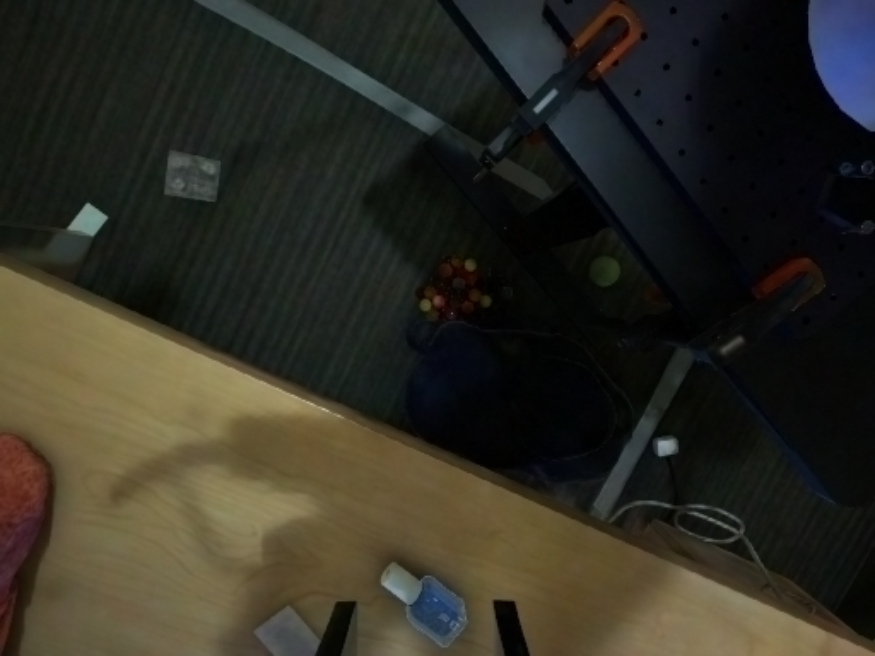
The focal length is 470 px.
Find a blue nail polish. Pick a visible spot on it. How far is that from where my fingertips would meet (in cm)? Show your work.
Where the fingertips would meet: at (425, 622), depth ≈ 16.6 cm
Blue nail polish: at (431, 605), depth ≈ 34.8 cm
Forward = object depth - fingertip depth = 34.8 - 16.6 = 18.2 cm
Right of the fingertips ≈ 0.0 cm
Down from the fingertips ≈ 10.1 cm
Total distance = √(forward² + right² + down²) = √(18.2² + 0.0² + 10.1²) = 20.8 cm
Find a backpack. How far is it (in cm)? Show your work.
Location: (564, 398)
Opposite edges: (403, 396), (630, 403)
Apparent size = √((630 - 403)² + (403 - 396)²) = 227 px
Physical size ≈ 49.2 cm
Distance = focal length × physical size / apparent size = 470 × 49.2 / 227 = 101.9 cm
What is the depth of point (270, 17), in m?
1.009
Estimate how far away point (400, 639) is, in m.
0.379
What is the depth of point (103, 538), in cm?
35.6
